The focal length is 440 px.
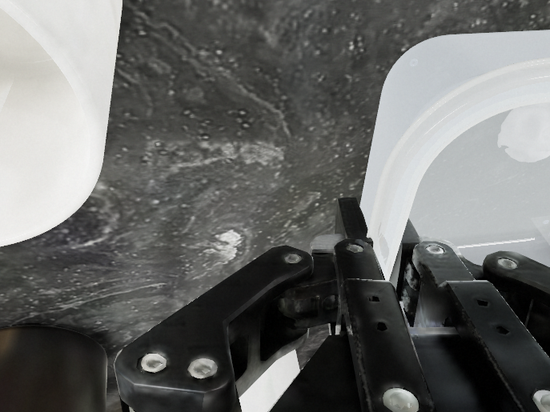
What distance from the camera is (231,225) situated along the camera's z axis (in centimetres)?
26.3

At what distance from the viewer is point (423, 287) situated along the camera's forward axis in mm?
118

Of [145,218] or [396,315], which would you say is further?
[145,218]

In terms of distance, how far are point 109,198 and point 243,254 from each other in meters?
0.09

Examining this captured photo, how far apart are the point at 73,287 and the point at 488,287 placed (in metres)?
0.25

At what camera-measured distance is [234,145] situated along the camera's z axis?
220 millimetres

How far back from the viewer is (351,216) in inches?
5.99

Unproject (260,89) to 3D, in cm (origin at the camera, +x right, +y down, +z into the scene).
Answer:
(-0.6, -5.2, 19.9)

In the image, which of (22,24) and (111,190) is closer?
(22,24)

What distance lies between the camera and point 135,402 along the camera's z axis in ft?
0.27

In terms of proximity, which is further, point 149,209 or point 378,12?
point 149,209

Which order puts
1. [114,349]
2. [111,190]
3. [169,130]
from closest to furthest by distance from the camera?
[169,130], [111,190], [114,349]

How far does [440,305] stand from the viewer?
0.346ft

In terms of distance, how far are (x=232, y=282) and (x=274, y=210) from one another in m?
0.15

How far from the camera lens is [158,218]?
249 millimetres

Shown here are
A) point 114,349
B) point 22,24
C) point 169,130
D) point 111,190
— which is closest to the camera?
point 22,24

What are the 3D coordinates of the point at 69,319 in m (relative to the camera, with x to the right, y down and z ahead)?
(-0.141, 0.078, 0.307)

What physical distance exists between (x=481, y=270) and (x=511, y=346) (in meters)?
0.05

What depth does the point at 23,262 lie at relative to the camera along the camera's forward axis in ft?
0.84

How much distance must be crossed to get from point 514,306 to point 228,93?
5.50 inches

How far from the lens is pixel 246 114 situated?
0.682 ft

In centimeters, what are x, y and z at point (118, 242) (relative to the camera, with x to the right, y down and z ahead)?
(-9.0, 2.1, 25.8)

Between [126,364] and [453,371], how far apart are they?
0.209 ft
